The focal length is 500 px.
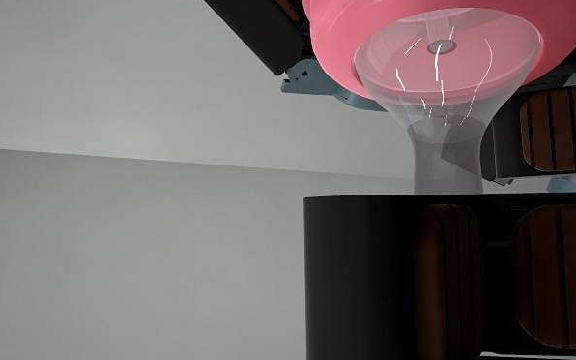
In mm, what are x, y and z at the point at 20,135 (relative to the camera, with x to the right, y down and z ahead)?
(-367, -62, 681)

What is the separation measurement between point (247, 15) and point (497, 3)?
0.098 metres

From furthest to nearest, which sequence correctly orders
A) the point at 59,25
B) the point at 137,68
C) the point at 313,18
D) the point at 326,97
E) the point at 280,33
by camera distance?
the point at 326,97 → the point at 137,68 → the point at 59,25 → the point at 280,33 → the point at 313,18

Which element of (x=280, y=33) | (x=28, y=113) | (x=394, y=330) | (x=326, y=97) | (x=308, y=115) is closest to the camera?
(x=394, y=330)

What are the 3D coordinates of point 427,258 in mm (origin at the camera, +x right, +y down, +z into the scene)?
(13, 8, 48)

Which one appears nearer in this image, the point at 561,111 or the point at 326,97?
the point at 561,111

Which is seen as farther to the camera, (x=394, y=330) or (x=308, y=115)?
(x=308, y=115)

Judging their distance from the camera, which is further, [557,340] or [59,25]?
[59,25]

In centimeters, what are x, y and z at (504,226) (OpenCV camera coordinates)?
(3.0, 0.7, 7.1)

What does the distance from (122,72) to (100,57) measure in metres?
0.029

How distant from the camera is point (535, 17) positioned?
8.8 centimetres

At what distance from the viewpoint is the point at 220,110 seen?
55.8cm

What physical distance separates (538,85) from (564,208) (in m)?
0.131

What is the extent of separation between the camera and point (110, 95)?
539 mm

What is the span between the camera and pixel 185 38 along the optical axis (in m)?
0.421

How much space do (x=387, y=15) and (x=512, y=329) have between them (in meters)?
0.056

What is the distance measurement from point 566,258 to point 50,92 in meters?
0.573

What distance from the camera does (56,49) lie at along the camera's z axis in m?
0.454

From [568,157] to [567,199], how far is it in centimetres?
5.1

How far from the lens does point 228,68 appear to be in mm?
465

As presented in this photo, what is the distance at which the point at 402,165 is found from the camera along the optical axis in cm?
68.7

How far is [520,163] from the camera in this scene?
115 mm

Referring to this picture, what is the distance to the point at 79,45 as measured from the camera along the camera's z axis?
44.4 cm
